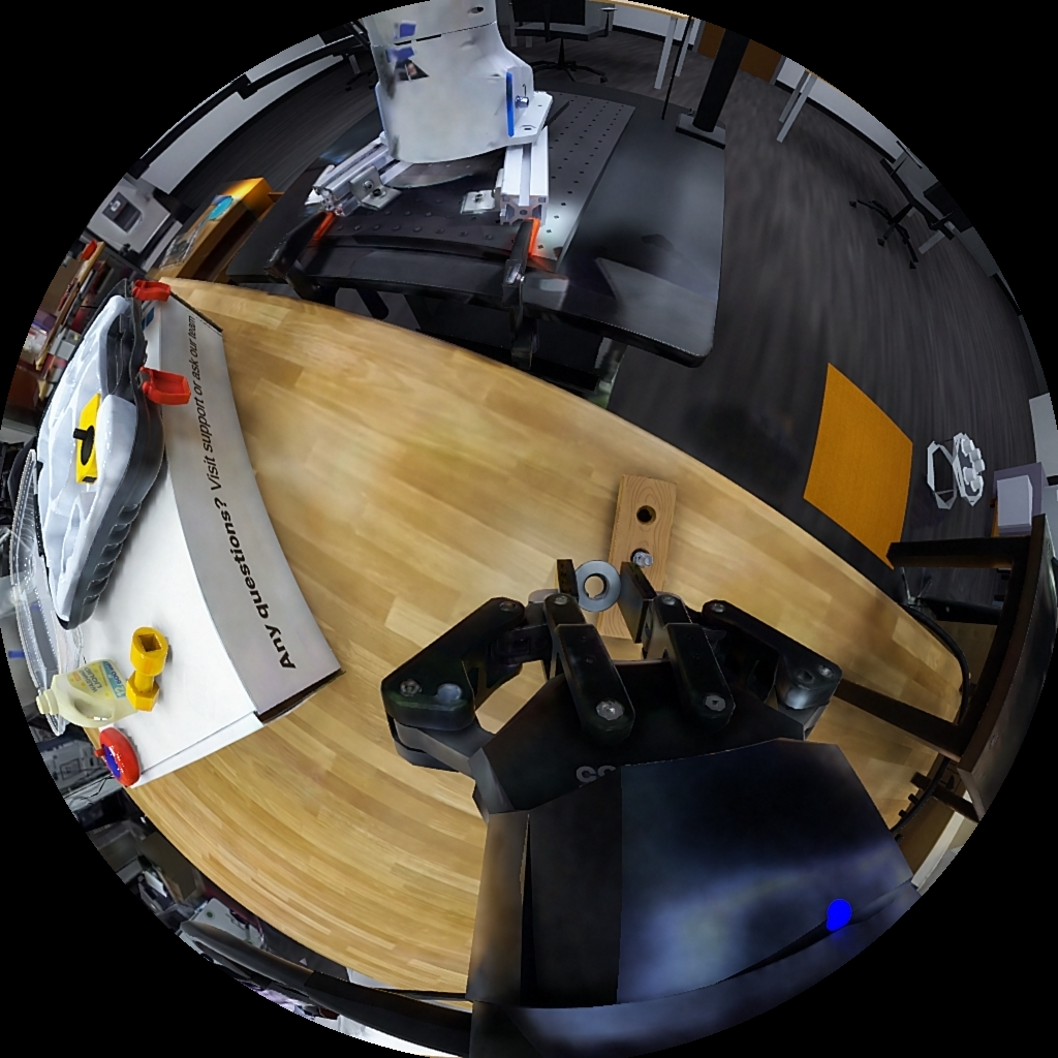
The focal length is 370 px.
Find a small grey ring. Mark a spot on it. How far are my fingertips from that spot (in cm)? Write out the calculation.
Where the fingertips would meet: pixel (594, 579), depth ≈ 17.2 cm
Small grey ring: pixel (615, 590), depth ≈ 16.6 cm
Ahead = object depth − fingertip depth = 16.6 − 17.2 = -0.6 cm
Right of the fingertips ≈ 0.9 cm
Down from the fingertips ≈ 0.4 cm
Total distance = √(ahead² + right² + down²) = √((-0.6)² + 0.9² + 0.4²) = 1.2 cm
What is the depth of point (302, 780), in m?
0.26
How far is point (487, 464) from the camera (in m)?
0.28
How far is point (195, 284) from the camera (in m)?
0.30
